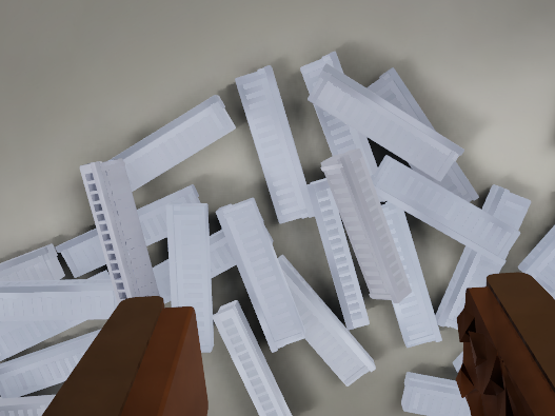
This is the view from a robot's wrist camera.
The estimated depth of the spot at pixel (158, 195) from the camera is 14.0 centimetres.
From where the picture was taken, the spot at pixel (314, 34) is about 13.4 centimetres away.
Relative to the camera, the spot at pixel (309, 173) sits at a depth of 13.8 centimetres.
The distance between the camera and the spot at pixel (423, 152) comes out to 12.7 centimetres.
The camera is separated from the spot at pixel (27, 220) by 14.3 centimetres.
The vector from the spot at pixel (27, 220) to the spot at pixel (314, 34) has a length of 7.2 centimetres.
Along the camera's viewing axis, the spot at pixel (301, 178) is 13.3 centimetres out.
